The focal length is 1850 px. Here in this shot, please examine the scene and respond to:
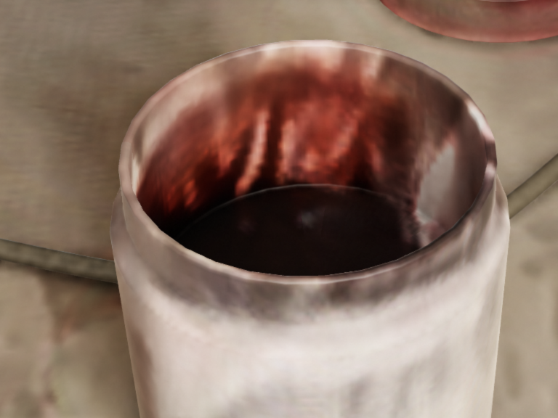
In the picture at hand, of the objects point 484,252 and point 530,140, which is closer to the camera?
point 484,252

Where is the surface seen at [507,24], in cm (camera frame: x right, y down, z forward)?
(7.9, -6.4, 63.7)

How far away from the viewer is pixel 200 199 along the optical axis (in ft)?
1.64

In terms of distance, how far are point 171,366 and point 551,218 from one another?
174 millimetres

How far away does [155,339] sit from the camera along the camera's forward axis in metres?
0.45

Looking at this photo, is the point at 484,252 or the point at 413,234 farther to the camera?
the point at 413,234

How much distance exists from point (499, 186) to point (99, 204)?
0.554ft

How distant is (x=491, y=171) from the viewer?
44.0cm

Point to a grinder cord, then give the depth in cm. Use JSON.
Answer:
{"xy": [107, 266], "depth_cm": 55.6}

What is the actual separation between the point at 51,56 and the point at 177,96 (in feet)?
0.61

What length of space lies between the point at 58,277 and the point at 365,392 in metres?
0.16

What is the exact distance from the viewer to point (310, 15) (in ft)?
2.17

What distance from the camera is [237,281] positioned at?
16.44 inches

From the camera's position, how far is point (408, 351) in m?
0.43

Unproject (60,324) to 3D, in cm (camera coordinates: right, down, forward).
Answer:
(-6.5, 3.4, 54.8)

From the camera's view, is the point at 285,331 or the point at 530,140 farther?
the point at 530,140

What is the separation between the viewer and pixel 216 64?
1.562 feet

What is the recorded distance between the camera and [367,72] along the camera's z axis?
48.2cm
